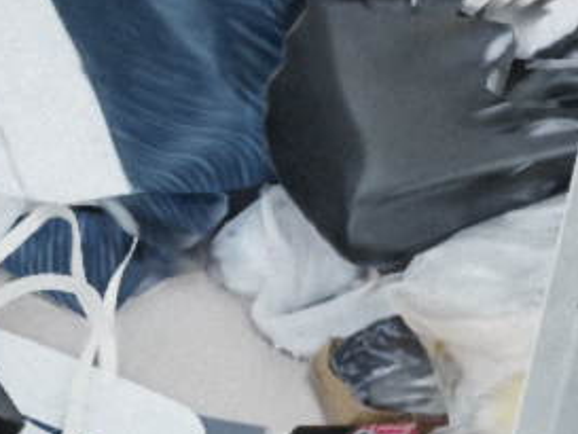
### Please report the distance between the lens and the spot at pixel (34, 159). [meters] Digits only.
4.43

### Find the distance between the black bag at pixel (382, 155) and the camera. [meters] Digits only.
4.38

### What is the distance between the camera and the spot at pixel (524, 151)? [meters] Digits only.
4.36

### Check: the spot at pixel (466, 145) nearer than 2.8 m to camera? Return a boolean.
False

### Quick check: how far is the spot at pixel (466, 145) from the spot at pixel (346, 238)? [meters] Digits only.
0.20

